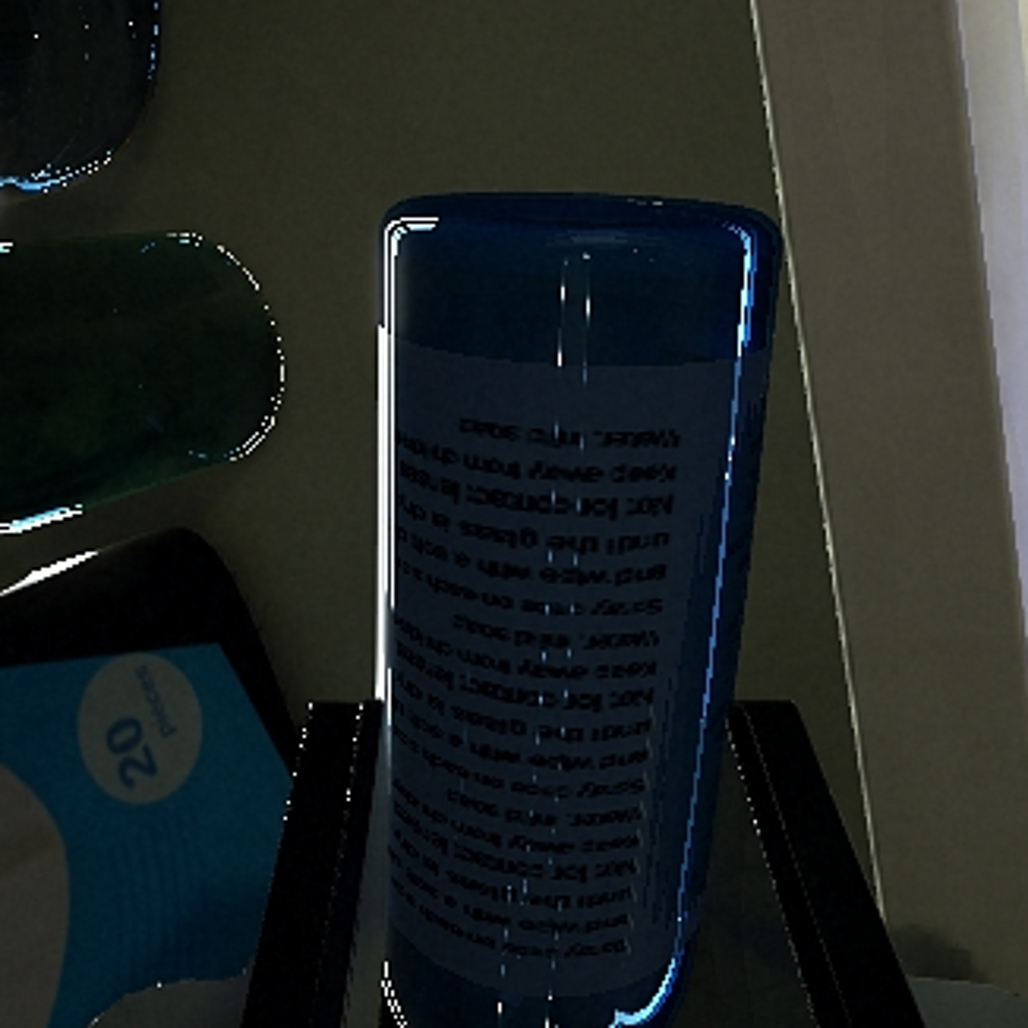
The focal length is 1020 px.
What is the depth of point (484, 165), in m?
0.127
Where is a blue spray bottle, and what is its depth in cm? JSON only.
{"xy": [566, 629], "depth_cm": 7.7}
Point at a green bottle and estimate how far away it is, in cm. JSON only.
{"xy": [175, 361], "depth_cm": 13.6}
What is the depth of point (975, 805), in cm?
11.3
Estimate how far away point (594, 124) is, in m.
0.118
